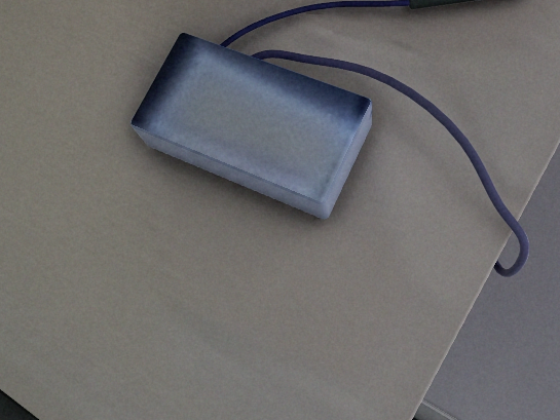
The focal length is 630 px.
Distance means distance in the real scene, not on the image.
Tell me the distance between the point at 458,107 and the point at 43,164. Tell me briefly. Around 0.225 m.
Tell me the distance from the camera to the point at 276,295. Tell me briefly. It's 0.310 m away.
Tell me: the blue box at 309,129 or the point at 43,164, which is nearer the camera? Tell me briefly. That's the blue box at 309,129.
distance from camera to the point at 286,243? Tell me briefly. The depth is 0.317 m.
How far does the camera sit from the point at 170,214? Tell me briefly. 0.330 m from the camera.
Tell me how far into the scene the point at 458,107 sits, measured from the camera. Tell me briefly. Approximately 0.327 m.
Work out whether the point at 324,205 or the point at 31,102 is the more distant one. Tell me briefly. Probably the point at 31,102.
